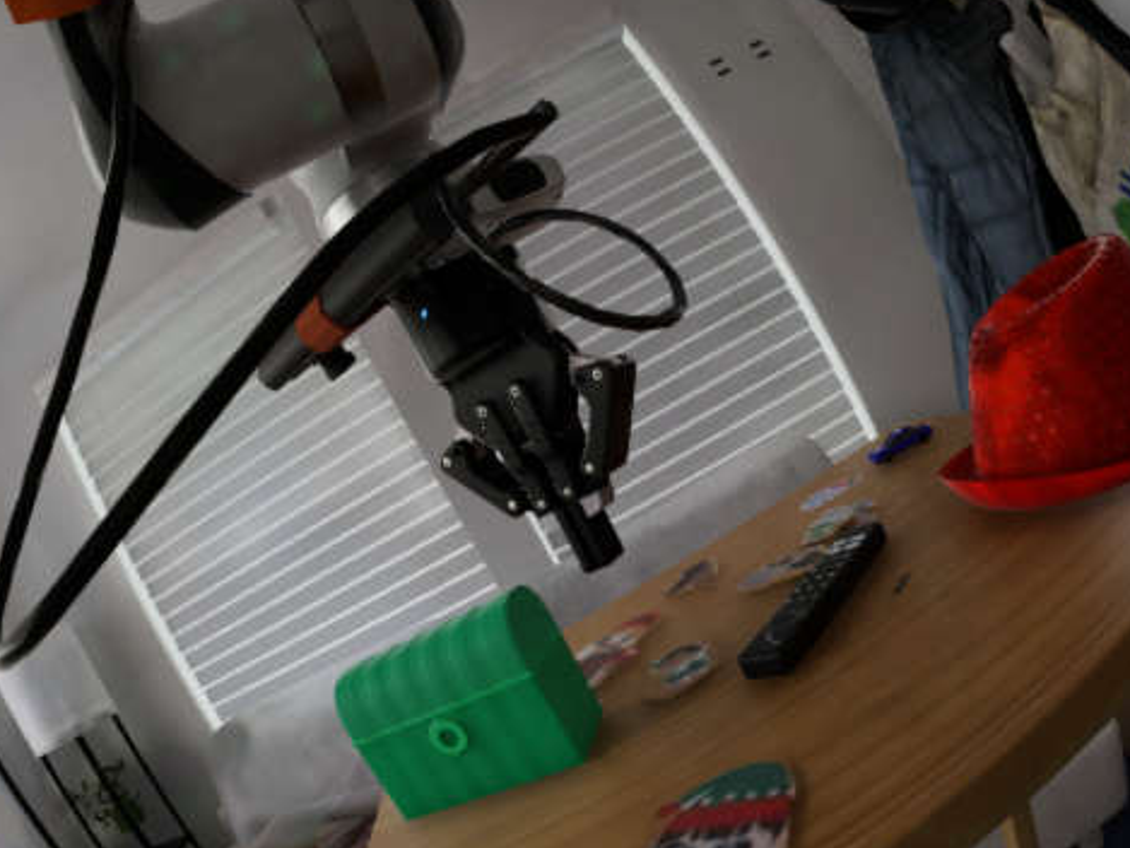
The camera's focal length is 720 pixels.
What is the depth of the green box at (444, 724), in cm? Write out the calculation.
Real size ≈ 14.0 cm
Edge pixels: (366, 762), (575, 662)
Size in pixels = √((575 - 366)² + (762 - 662)²) = 232 px
Distance from the camera = focal length · real size / size in pixels = 720 · 14.0 / 232 = 43.4 cm
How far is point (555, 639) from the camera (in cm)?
41.8
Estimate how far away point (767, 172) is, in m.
1.52
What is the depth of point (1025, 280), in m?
0.35
